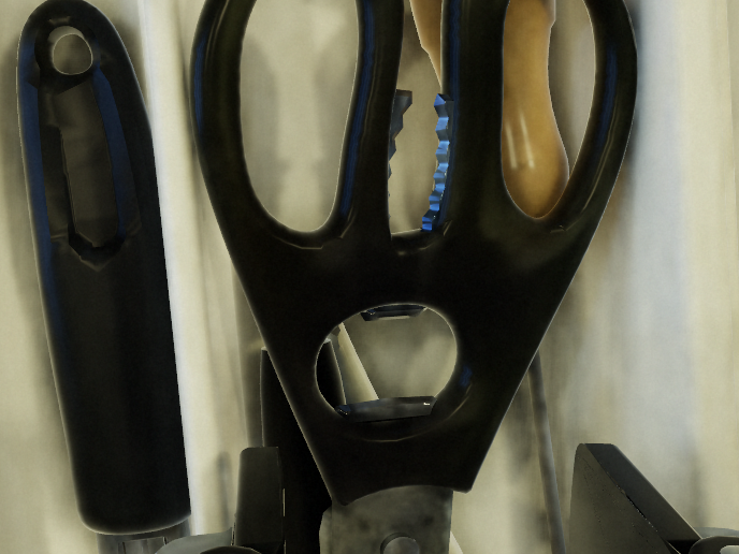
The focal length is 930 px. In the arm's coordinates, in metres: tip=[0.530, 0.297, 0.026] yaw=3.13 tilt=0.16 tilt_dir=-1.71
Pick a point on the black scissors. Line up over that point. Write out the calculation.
Black scissors: at (395, 508)
Going straight down, the gripper lands at: (409, 478)
Error right in the image ≈ -0.002 m
Error up in the image ≈ -0.006 m
Image right, in the arm's axes = (cos(yaw), sin(yaw)) = (cos(3.13), sin(3.13)) = (-1.000, 0.012)
Image up, in the arm's axes = (-sin(yaw), cos(yaw)) = (-0.012, -1.000)
Move = error right × image right + error up × image up = -0.002 × (-1.000, 0.012) + (-0.006) × (-0.012, -1.000) = (0.002, 0.006) m
New position = tip + move = (0.530, 0.297) + (0.002, 0.006) = (0.532, 0.303) m
Length of the move = √(0.002² + 0.006²) = 0.006 m
Already lined up (within 0.02 m)? 0.006 < 0.02, so yes
